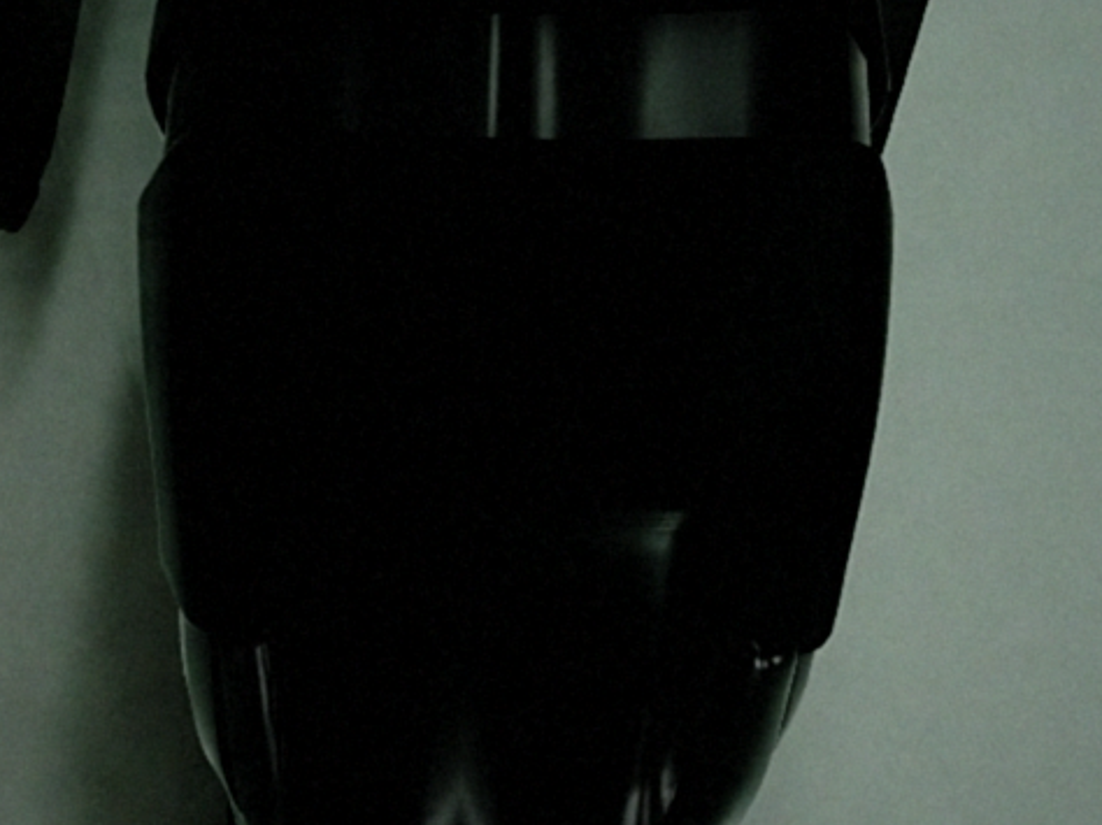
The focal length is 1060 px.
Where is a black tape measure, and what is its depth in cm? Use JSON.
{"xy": [584, 214], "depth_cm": 5.2}
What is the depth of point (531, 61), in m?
0.055
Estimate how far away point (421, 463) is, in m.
0.053
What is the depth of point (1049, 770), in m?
0.118
